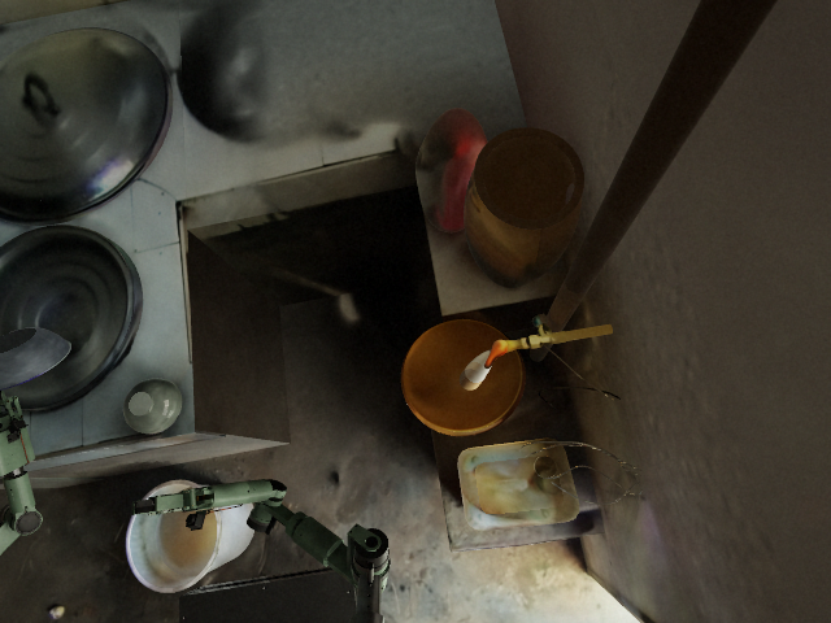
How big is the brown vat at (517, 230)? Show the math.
Physical span ≈ 37.7 cm
Opposite edges: (506, 288), (537, 128)
Span in the image = √((537 - 506)² + (288 - 128)²) = 163 px
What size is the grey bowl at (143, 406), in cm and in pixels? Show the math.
Physical span ≈ 13.4 cm
Opposite edges: (152, 378), (152, 433)
Span in the image = 433 - 378 = 55 px
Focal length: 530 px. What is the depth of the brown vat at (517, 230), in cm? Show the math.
Depth = focal length · physical span / span in the image = 530 · 37.7 / 163 = 122.6 cm
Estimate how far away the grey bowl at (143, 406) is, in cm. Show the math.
Depth = focal length · physical span / span in the image = 530 · 13.4 / 55 = 129.1 cm
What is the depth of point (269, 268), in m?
1.833
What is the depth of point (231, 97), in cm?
161.4
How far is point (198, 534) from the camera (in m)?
1.785
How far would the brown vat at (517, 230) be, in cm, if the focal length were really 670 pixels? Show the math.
Depth = focal length · physical span / span in the image = 670 · 37.7 / 163 = 155.0 cm
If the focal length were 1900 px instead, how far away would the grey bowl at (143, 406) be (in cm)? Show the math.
Depth = focal length · physical span / span in the image = 1900 · 13.4 / 55 = 462.9 cm
